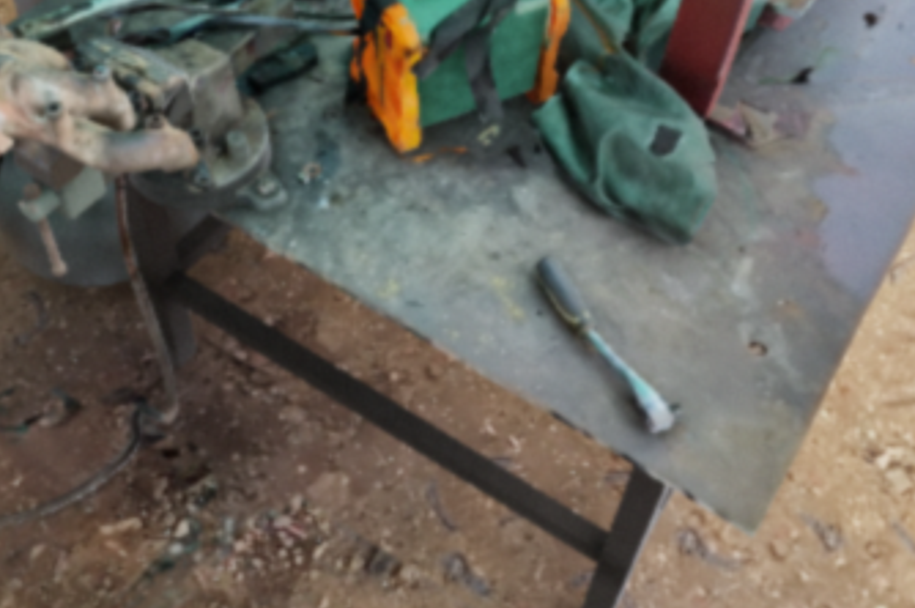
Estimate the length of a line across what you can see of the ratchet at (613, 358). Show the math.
Actual size ≈ 25.4 cm
Edge pixels: (535, 266), (670, 425)
Size in the image = √((670 − 535)² + (425 − 266)²) = 209 px
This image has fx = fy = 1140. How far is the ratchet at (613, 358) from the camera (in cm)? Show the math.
Depth = focal length × actual size / size in the image = 1140 × 25.4 / 209 = 138.5 cm
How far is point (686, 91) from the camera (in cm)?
156.7
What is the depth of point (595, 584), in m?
1.78
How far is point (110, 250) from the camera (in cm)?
213.3
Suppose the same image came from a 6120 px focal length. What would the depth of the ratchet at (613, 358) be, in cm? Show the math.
Depth = focal length × actual size / size in the image = 6120 × 25.4 / 209 = 743.8 cm
